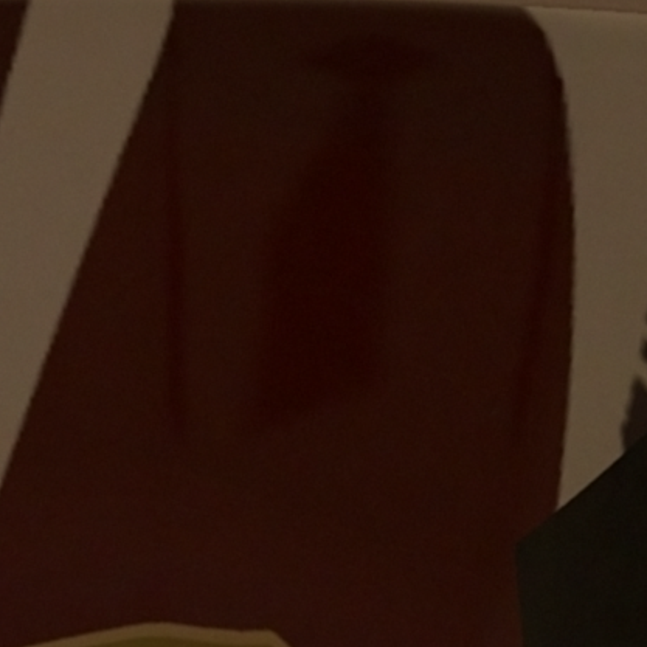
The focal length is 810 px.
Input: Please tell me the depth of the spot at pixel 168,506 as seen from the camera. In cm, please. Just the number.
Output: 7.9
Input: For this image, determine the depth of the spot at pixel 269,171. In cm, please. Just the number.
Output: 6.2
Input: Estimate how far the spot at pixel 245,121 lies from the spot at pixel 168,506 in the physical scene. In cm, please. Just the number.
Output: 3.9
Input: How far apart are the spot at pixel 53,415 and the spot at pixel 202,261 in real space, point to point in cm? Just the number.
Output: 2.1
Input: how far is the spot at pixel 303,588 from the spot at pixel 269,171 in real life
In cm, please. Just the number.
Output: 3.9
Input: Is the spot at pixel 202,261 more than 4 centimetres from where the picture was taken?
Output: Yep.
